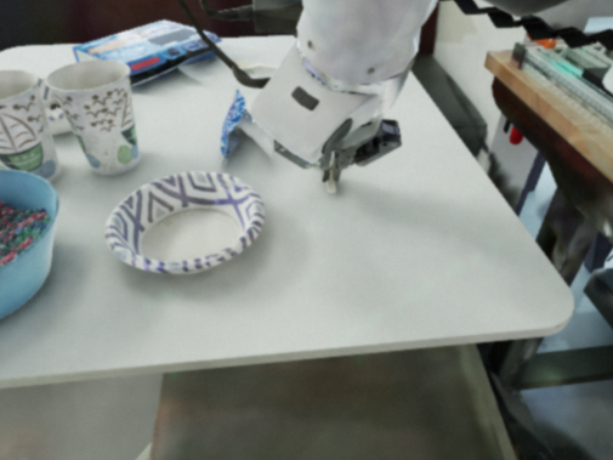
- Work out how far the snack wrapper seen at x=245, y=121 is from the camera's viewpoint.
(a) 23.1 centimeters (b) 62.2 centimeters (c) 102.1 centimeters (d) 37.9 centimeters
- (b)
- Tell me the distance from the camera to point x=67, y=196.
(a) 19.4 centimeters (b) 31.9 centimeters (c) 52.5 centimeters (d) 86.4 centimeters
- (c)
- Do you think point x=24, y=437 or the empty patterned paper bowl seen at x=166, y=220 is closer to the camera?
(a) point x=24, y=437 (b) the empty patterned paper bowl seen at x=166, y=220
- (b)
